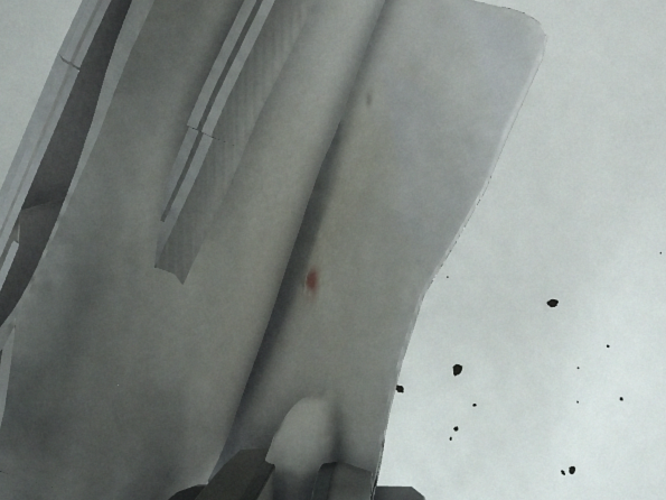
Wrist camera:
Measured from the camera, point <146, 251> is 125 millimeters away.
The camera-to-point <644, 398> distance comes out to 333 millimeters.
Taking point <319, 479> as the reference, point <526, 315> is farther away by 211 millimeters.
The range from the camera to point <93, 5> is 125 millimeters.
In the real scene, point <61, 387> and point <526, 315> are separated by 235 millimeters, point to point.
